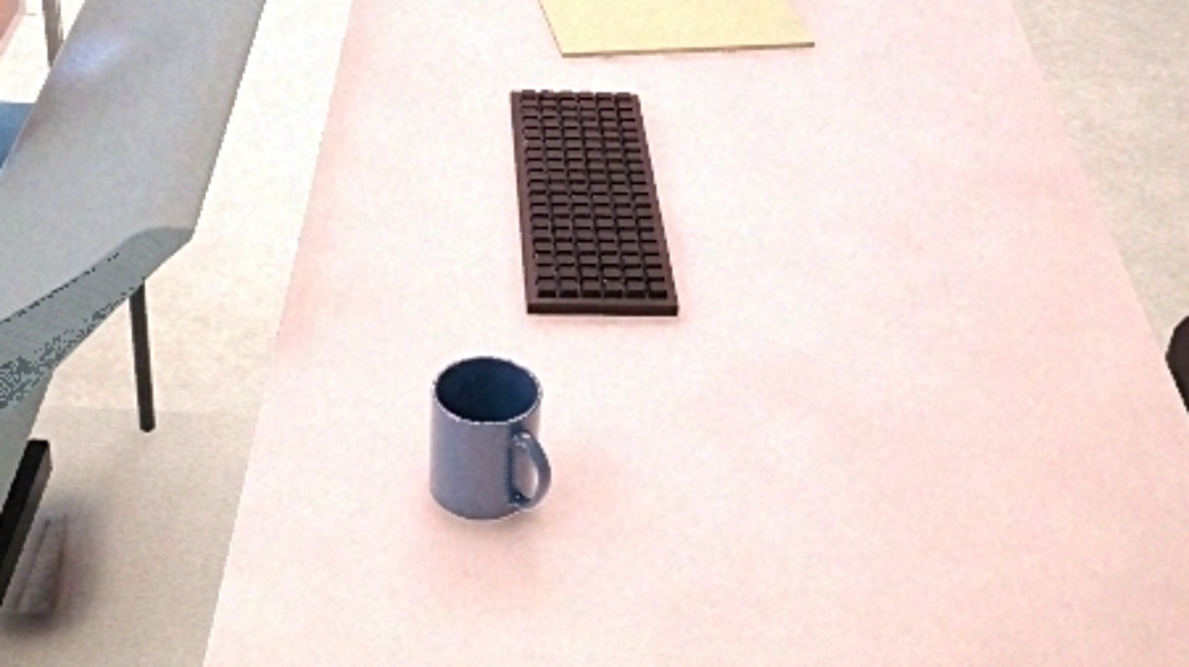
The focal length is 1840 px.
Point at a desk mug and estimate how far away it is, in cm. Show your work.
Location: (496, 467)
Endpoints: (489, 355), (489, 522)
Apparent size = 522 − 355 = 167 px
Actual size ≈ 12.0 cm
Depth = focal length × actual size / apparent size = 1840 × 12.0 / 167 = 132.2 cm
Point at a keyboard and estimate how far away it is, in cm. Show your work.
Location: (589, 148)
Endpoints: (517, 208), (658, 198)
Apparent size = √((658 − 517)² + (208 − 198)²) = 141 px
Actual size ≈ 13.3 cm
Depth = focal length × actual size / apparent size = 1840 × 13.3 / 141 = 173.6 cm
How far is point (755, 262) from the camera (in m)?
1.645
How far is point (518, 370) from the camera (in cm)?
134.5
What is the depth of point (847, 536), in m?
1.358
